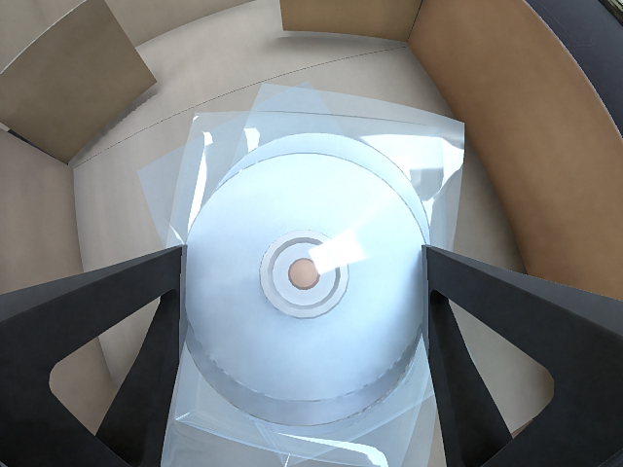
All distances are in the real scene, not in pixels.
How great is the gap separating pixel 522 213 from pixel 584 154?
1.76 inches

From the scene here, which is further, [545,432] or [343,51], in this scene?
[343,51]

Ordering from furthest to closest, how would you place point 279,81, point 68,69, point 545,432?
point 279,81 → point 68,69 → point 545,432

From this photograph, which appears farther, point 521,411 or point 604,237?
point 521,411

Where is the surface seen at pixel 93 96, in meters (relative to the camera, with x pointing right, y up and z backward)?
(-0.104, 0.065, -0.109)

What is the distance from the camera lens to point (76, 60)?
8.7 centimetres

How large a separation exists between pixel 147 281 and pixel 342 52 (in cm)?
14.2

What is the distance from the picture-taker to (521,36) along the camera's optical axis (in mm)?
72

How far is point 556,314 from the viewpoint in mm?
32

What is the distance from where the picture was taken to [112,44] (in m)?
0.094

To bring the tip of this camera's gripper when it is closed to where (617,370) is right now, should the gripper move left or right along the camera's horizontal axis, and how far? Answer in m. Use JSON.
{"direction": "right", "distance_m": 0.037}

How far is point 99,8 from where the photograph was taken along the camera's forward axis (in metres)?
0.076

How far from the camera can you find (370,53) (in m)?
0.139

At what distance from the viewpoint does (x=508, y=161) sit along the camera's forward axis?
10.7 cm

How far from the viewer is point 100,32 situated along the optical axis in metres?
0.085

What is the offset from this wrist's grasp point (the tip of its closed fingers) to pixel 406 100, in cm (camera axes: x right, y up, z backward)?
(4.8, 7.3, -4.4)

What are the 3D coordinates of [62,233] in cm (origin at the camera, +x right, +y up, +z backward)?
(-11.7, 0.0, -11.0)

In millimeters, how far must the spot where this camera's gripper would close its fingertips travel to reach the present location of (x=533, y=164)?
95

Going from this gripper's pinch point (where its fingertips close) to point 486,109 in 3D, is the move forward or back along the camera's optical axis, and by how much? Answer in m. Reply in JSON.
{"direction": "forward", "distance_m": 0.019}

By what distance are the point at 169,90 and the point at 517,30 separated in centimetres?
16.0

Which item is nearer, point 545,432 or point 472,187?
point 545,432

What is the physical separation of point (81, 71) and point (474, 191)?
185 millimetres

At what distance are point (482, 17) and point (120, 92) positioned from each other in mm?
166

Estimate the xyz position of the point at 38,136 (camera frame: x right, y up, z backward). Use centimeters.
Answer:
(-13.0, 4.6, -9.8)

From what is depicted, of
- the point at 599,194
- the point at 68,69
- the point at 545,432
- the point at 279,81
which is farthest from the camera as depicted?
the point at 279,81

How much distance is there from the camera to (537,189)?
0.096 meters
